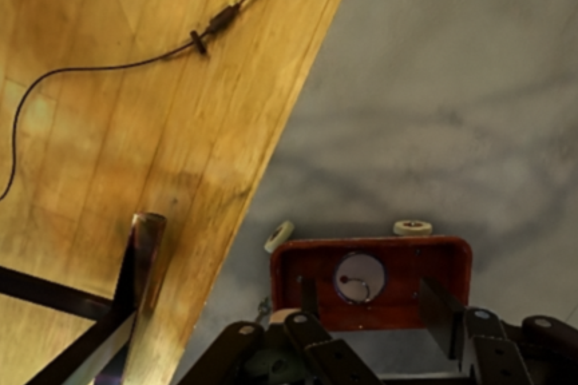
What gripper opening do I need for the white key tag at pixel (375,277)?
About 3.0 cm, judging by the image.
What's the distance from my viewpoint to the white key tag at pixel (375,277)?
That's 18.2 cm.
